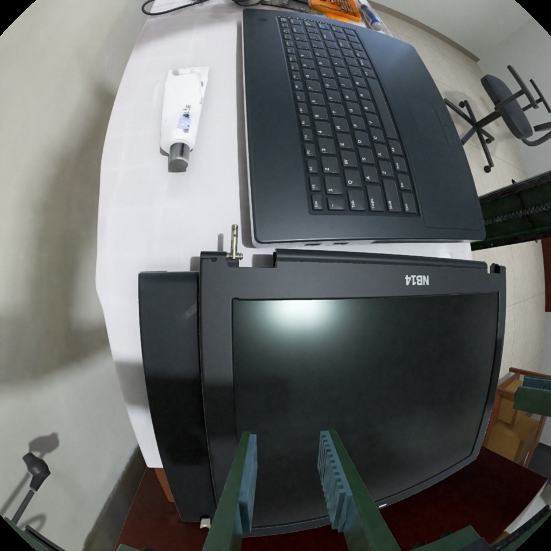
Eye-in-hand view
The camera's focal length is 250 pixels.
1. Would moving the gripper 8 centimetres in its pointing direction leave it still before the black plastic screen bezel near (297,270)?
No.
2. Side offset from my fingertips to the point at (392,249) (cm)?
Around 10.9 centimetres right.
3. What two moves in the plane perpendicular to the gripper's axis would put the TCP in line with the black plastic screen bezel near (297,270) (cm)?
Go 0.8 centimetres right and 9.3 centimetres up.
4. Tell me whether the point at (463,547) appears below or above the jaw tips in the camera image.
The point at (463,547) appears below the jaw tips in the camera image.
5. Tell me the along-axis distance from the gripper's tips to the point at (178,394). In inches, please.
Looks like 2.0 inches.
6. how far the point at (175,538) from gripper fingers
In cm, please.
My estimate: 28.4 centimetres.
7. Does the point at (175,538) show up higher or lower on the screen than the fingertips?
In the frame, the point at (175,538) appears lower than the fingertips.
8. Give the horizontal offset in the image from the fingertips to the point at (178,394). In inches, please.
Approximately 3.0 inches left.
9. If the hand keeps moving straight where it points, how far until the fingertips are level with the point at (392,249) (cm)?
12.0 centimetres or so.
